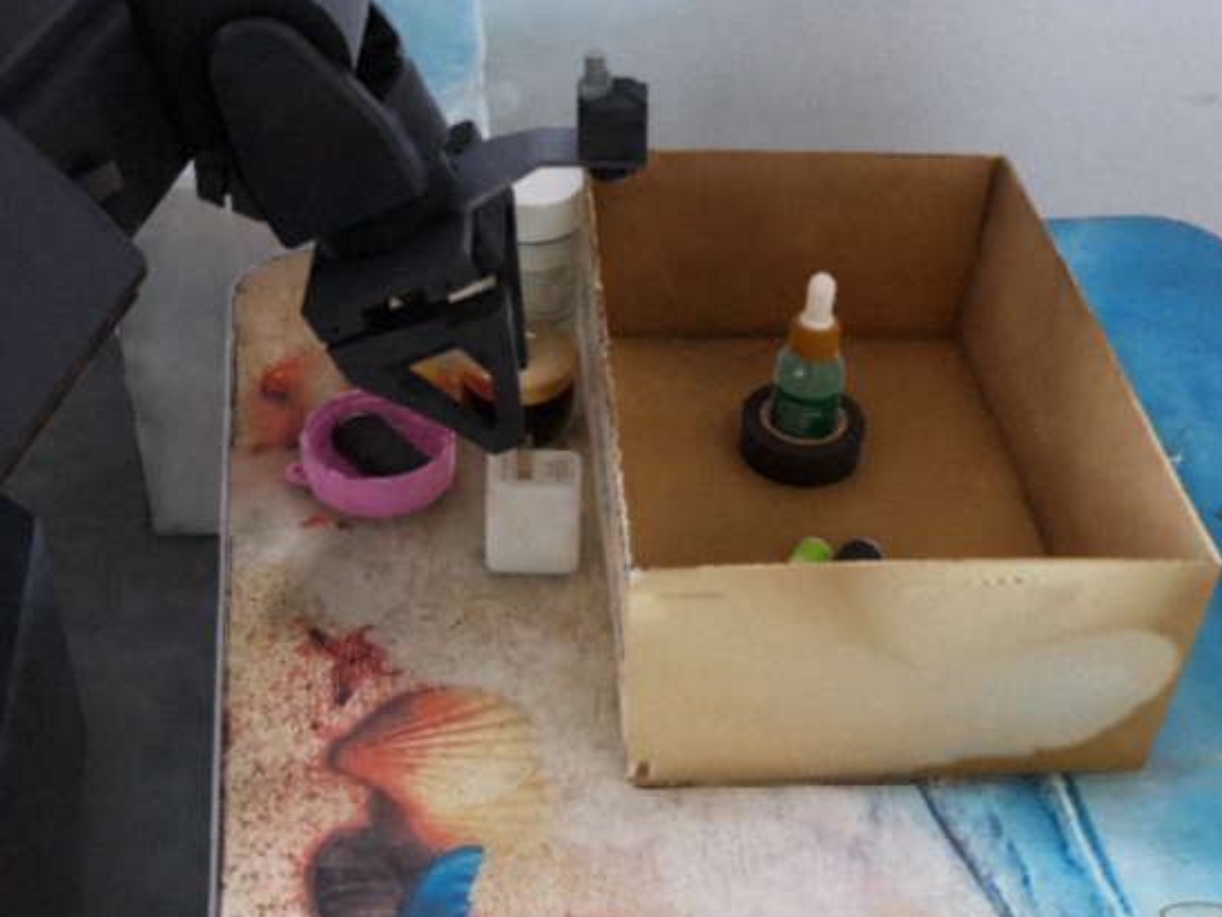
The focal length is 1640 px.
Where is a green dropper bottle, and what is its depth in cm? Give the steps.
Location: (817, 398)
Edge pixels: (772, 389), (840, 397)
Span in the image = √((840 - 772)² + (397 - 389)²) = 68 px
Actual span ≈ 3.1 cm
Distance from the camera = focal length × actual span / span in the image = 1640 × 3.1 / 68 = 74.8 cm
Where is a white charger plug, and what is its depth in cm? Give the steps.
Location: (531, 491)
Edge pixels: (534, 450), (534, 573)
Span in the image = 573 - 450 = 123 px
Actual span ≈ 5.4 cm
Distance from the camera = focal length × actual span / span in the image = 1640 × 5.4 / 123 = 72.0 cm
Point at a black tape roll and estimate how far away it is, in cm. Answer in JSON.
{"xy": [761, 442], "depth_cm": 74.7}
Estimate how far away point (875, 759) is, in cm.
62.2
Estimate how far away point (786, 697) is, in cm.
59.6
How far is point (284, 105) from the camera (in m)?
0.54
